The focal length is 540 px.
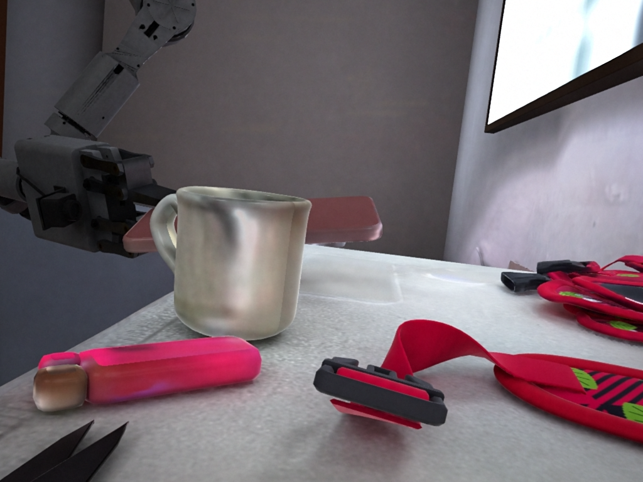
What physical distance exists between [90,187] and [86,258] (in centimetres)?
101.1

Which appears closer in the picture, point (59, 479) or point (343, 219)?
point (59, 479)

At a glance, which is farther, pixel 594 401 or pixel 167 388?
pixel 594 401

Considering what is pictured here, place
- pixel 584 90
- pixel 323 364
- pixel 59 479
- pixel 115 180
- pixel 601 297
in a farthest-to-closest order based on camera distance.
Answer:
pixel 584 90 → pixel 115 180 → pixel 601 297 → pixel 323 364 → pixel 59 479

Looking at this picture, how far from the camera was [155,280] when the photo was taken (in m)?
1.360

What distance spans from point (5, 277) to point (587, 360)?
4.898 ft

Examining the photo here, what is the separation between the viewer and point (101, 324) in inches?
54.72

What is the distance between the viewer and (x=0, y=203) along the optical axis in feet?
2.025

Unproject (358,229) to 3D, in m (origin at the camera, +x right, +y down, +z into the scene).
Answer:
(0.024, -0.008, 0.352)

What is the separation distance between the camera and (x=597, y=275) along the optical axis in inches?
17.78

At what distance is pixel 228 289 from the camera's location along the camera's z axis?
0.227m

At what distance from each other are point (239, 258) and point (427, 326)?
0.266 feet

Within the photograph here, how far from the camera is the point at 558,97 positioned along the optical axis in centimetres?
156.0

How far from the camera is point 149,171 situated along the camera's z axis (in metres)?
0.443

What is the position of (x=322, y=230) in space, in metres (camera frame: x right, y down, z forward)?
(0.001, -0.007, 0.352)

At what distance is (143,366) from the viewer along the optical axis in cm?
17.2

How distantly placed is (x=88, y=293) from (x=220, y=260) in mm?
1289

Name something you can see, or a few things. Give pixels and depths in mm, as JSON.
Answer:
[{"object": "red patterned dog harness", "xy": [569, 391], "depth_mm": 208}, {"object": "pink plastic lighter", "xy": [55, 376], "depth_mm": 158}, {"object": "black thread snips", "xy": [52, 470], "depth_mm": 124}, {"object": "cream mug", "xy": [257, 242], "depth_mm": 226}]
